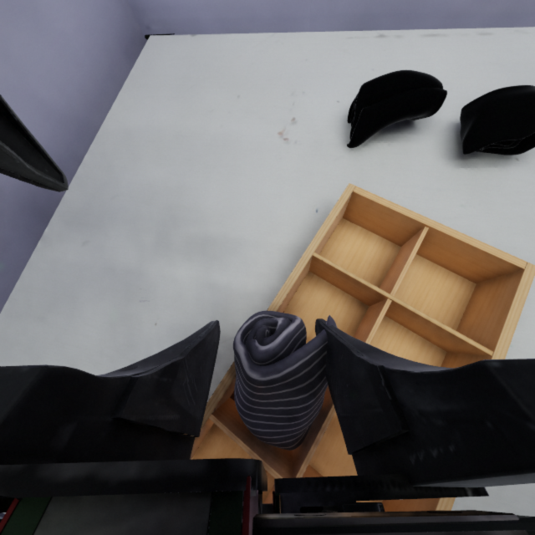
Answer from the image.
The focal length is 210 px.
Which side would I find the surface at (x=49, y=113) on relative to my fingers, left or right?
A) left B) right
=> A) left
fingers to the black rolled cloth @ (x=369, y=104) how far
A) 12.9 cm B) 27.0 cm C) 2.9 cm D) 6.1 cm
=> B) 27.0 cm
Tell me the gap between the fingertips and the surface at (x=227, y=245).
A) 41.8 cm B) 23.2 cm C) 12.9 cm
=> C) 12.9 cm
How far forward along the tool axis does the surface at (x=207, y=185) sit relative to the gripper's fingertips?
A) 42.9 cm B) 19.6 cm
=> B) 19.6 cm
Which side of the fingers is the surface at (x=207, y=185) on, and how far over?
A) 7.5 cm right B) 7.5 cm left
=> B) 7.5 cm left
